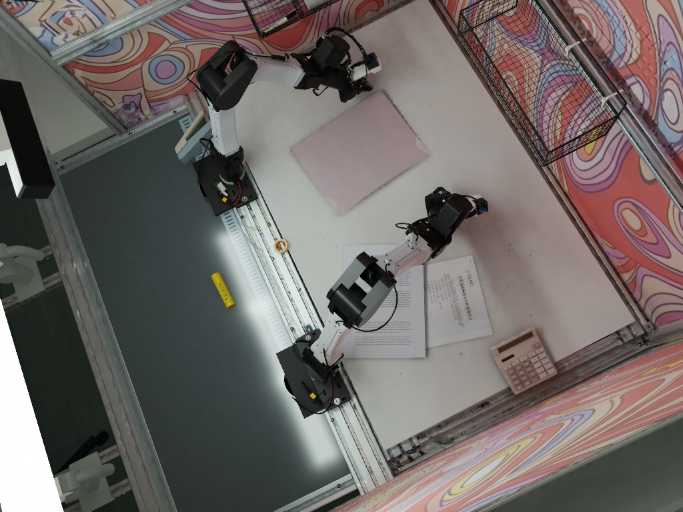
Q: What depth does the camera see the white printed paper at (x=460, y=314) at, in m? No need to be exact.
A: 1.5 m
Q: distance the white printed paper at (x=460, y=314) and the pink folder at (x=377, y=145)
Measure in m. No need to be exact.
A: 0.5 m
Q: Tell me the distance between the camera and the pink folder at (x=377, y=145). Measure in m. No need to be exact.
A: 1.6 m
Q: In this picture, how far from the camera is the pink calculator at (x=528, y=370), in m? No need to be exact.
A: 1.4 m
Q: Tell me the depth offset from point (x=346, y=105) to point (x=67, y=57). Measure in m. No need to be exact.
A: -0.3 m
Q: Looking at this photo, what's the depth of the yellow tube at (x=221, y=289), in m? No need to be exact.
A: 1.6 m
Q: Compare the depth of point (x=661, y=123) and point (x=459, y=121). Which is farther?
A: Point (x=459, y=121)
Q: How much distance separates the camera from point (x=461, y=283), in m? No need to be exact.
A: 1.5 m
